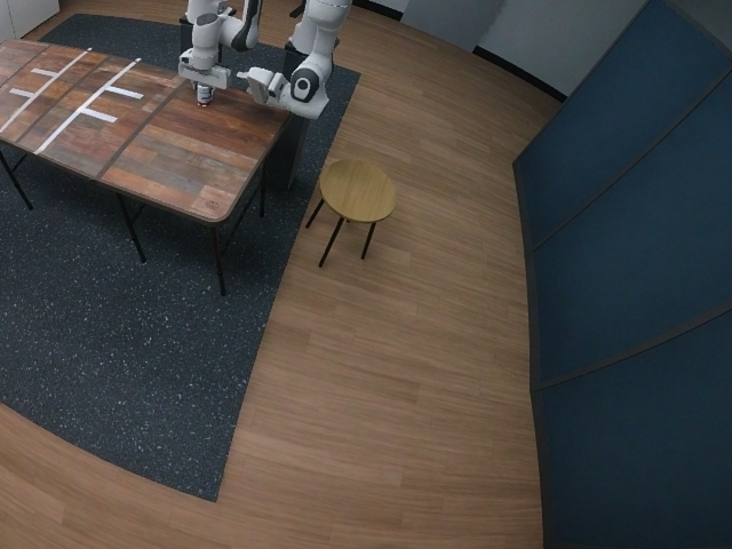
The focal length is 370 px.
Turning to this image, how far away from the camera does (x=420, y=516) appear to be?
4.615 feet

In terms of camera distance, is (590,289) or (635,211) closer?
(635,211)

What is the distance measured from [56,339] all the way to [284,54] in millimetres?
2538

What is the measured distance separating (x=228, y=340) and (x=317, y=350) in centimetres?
39.8

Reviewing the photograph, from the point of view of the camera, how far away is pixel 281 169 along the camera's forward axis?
1825 mm

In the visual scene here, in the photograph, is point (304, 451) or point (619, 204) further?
point (619, 204)

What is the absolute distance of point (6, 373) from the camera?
106.7 cm

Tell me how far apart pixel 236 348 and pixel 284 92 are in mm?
1042

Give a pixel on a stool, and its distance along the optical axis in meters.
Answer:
[376, 197], 1.549 meters

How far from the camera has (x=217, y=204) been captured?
1002 millimetres

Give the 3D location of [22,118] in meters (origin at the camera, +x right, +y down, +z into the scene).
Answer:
(-1.300, -0.591, 0.894)

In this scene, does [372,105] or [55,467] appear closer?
[55,467]

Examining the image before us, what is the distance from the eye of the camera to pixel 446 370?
1781 mm

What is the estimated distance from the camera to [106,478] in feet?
3.555

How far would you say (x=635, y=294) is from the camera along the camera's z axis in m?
1.347

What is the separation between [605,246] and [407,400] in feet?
4.087

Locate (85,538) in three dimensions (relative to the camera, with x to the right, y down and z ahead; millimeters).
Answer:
(-1127, 1058, 924)

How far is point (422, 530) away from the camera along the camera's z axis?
54.24 inches
